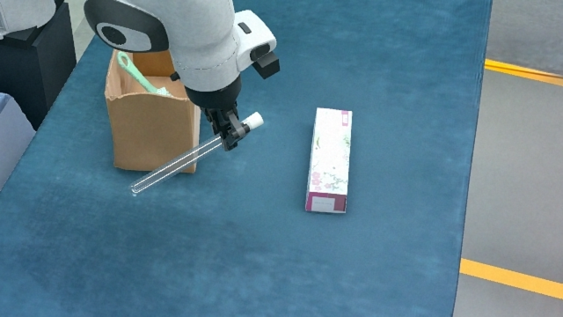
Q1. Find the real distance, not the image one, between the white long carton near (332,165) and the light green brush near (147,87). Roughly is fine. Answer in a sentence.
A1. From the white long carton near (332,165) to the light green brush near (147,87) it is 33 cm.

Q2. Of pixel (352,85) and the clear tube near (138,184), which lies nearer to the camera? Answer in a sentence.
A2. Weighing pixel (352,85) against the clear tube near (138,184) for camera distance, the nearer is the clear tube near (138,184).

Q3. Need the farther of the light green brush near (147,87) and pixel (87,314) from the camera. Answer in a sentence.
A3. When the light green brush near (147,87) and pixel (87,314) are compared by camera distance, the farther is the light green brush near (147,87).

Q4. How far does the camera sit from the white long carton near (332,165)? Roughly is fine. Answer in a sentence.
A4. The camera is separated from the white long carton near (332,165) by 150 cm.

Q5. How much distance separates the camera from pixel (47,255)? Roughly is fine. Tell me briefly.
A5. The range from the camera to pixel (47,255) is 141 cm.

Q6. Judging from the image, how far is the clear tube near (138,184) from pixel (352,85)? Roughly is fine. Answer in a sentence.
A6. Going straight from the clear tube near (138,184) to pixel (352,85) covers 52 cm.

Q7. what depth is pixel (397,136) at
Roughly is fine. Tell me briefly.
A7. Measured from the camera, pixel (397,136) is 162 cm away.

